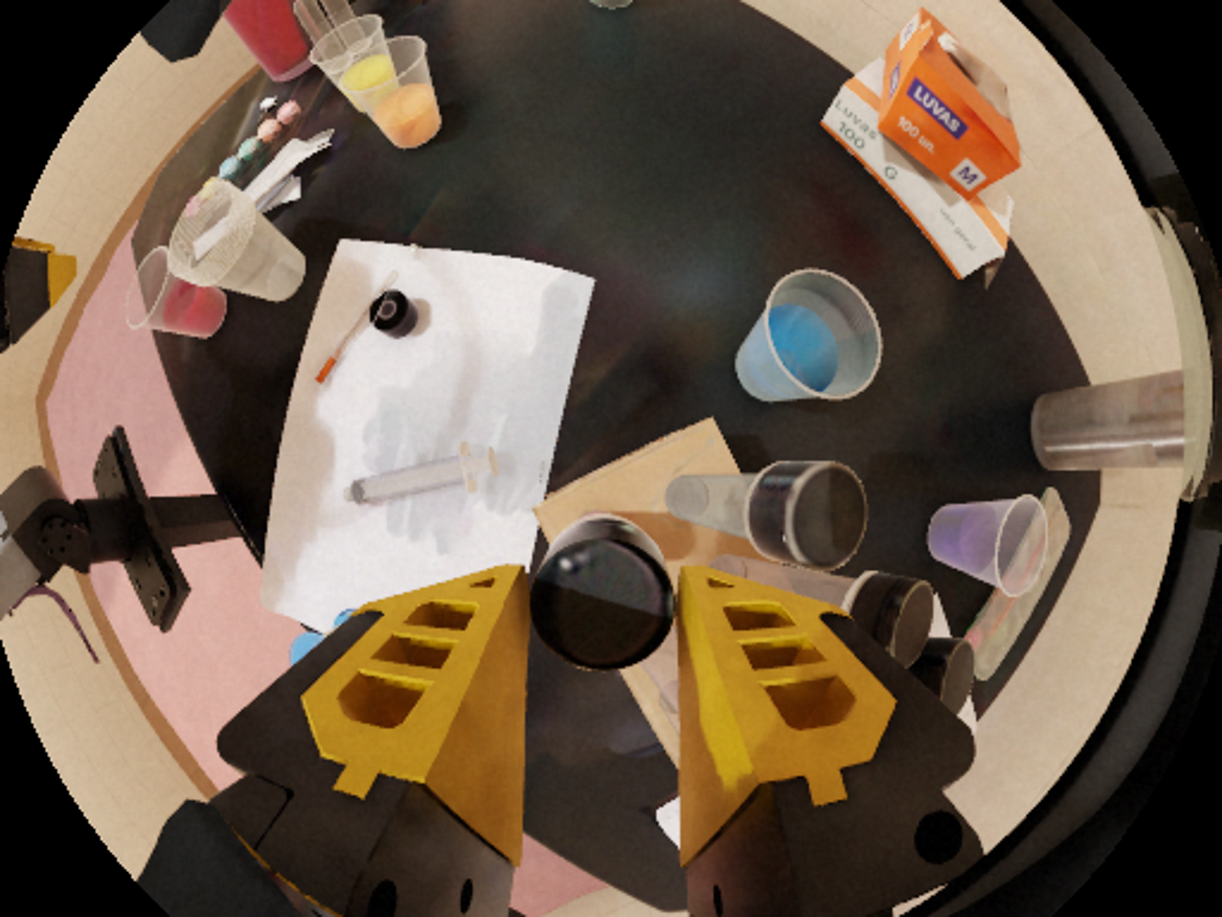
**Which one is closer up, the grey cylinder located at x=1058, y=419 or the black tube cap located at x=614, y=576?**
the black tube cap

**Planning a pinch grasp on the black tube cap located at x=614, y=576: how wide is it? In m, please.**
approx. 0.029 meters

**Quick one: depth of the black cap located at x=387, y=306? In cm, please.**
approx. 25.5 centimeters

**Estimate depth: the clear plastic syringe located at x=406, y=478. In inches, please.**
approx. 10.0 inches

